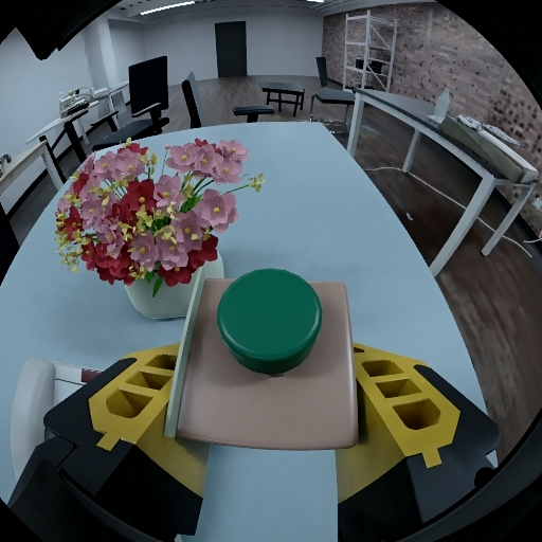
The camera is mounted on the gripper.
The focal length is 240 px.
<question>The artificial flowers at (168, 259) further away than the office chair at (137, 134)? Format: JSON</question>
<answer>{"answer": false}</answer>
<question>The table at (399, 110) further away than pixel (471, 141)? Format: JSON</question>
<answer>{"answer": true}</answer>
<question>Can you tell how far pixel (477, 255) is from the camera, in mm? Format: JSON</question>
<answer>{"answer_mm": 1341}</answer>
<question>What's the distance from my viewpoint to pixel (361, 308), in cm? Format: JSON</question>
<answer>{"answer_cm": 27.6}</answer>
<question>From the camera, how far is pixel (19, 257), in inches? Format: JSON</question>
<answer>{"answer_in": 12.9}</answer>
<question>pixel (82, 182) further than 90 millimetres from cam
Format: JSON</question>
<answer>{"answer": true}</answer>
